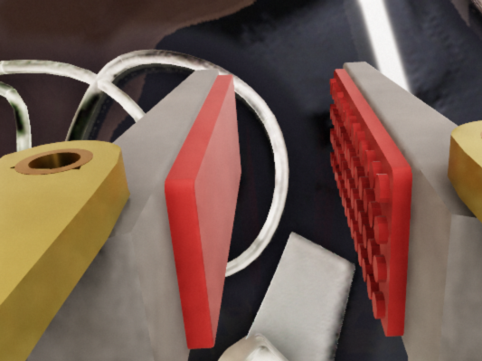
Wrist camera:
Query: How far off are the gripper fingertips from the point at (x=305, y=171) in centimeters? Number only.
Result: 1.8
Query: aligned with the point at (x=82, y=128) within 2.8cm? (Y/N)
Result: N
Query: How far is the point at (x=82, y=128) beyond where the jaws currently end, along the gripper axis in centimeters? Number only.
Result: 1.2
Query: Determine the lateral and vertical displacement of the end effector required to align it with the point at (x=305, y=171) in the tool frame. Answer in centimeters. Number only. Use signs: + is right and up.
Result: (0.5, -1.4)
